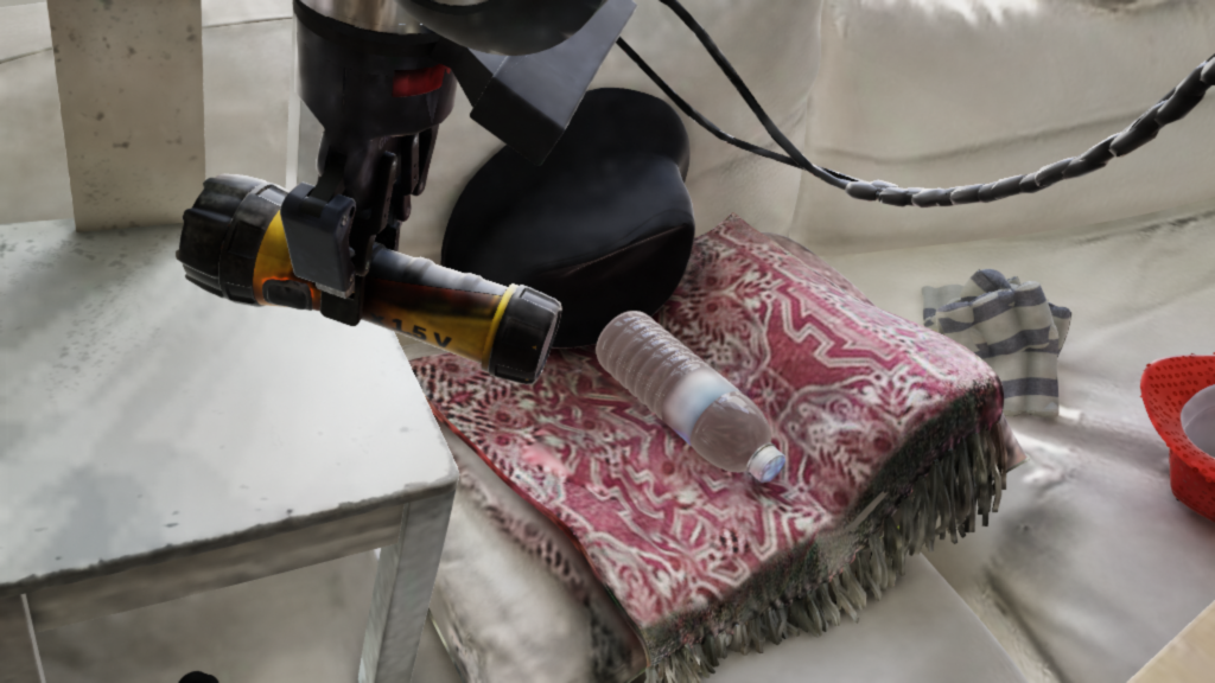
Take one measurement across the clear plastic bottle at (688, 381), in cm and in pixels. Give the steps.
Physical span ~ 6.1 cm
Edge pixels: (658, 417), (706, 362)
Apparent span = sqrt((706 - 658)**2 + (417 - 362)**2) = 73 px
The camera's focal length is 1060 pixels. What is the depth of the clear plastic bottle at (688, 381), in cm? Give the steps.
Depth = focal length * physical span / apparent span = 1060 * 6.1 / 73 = 88.6 cm
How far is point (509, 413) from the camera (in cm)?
88.5
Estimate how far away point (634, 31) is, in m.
0.938
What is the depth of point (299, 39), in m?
0.466
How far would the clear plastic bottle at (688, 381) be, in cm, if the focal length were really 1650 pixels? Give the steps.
Depth = focal length * physical span / apparent span = 1650 * 6.1 / 73 = 137.9 cm
